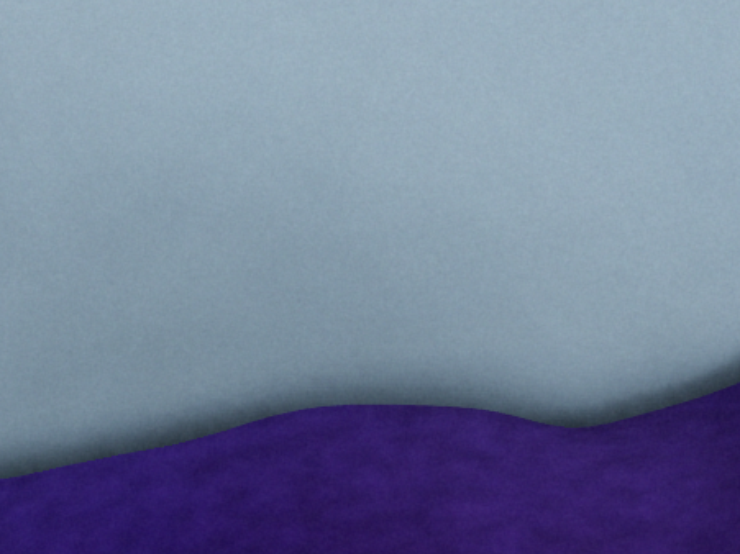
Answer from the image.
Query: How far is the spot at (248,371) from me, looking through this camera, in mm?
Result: 214 millimetres
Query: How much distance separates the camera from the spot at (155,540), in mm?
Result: 194 millimetres
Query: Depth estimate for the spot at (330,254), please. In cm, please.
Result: 22 centimetres
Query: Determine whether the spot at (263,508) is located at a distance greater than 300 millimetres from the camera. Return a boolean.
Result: False
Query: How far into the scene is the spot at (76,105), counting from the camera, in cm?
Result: 23 centimetres
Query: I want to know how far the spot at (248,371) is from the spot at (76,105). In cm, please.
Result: 4 centimetres
